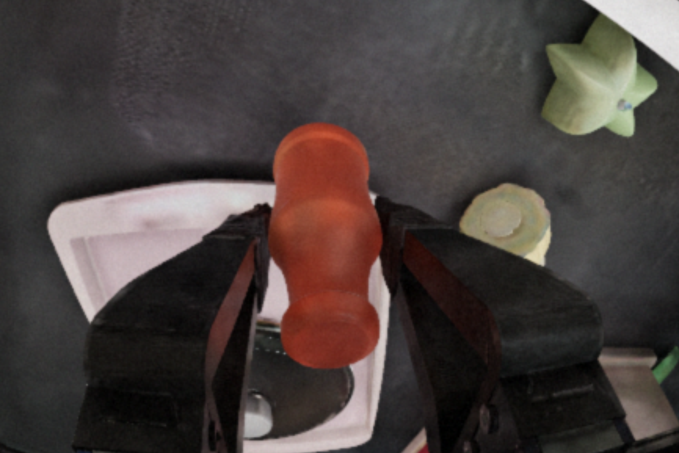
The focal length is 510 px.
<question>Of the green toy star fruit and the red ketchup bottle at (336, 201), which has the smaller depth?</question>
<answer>red ketchup bottle</answer>
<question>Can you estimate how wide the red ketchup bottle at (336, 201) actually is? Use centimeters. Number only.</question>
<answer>2.8</answer>
